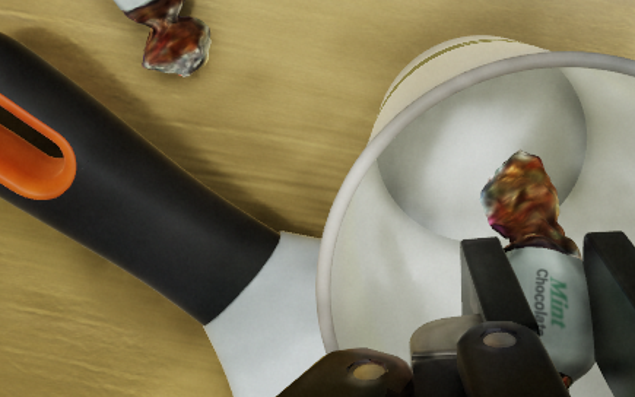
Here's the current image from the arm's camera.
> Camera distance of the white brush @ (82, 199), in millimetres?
Roughly 240 mm from the viewpoint.
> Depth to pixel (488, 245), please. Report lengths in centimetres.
I'd estimate 16.3 cm.
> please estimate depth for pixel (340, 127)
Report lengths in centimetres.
Roughly 27.0 cm from the viewpoint.
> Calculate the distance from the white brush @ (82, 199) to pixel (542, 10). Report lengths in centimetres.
Best guess: 13.5 cm.
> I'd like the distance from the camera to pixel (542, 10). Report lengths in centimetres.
Maybe 25.8 cm.
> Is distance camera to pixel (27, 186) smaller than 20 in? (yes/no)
yes
